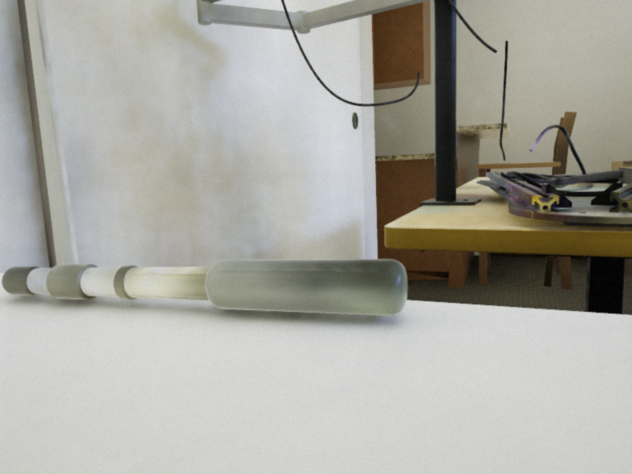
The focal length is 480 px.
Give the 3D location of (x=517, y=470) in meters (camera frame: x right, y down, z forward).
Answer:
(0.027, 0.031, 0.064)

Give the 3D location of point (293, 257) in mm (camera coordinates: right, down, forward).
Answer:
(-58, 52, 1234)

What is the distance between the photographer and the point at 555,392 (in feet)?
0.279

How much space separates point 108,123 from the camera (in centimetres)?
67.8

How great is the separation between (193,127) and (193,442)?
835mm

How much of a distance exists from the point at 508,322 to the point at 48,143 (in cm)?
64.2

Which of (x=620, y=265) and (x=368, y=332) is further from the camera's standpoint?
(x=620, y=265)

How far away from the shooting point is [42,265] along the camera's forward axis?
0.642m

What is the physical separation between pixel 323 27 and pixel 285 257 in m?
0.697

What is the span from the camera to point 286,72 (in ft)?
3.876

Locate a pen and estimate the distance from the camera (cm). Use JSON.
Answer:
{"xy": [67, 277], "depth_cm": 15.8}

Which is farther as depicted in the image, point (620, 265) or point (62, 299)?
point (620, 265)

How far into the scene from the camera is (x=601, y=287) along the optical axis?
129.8 centimetres

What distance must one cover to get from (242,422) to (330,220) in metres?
1.391

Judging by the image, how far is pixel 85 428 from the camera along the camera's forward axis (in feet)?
0.263

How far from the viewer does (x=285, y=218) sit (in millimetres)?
1187

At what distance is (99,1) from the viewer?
66.1cm

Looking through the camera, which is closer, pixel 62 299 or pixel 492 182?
pixel 62 299
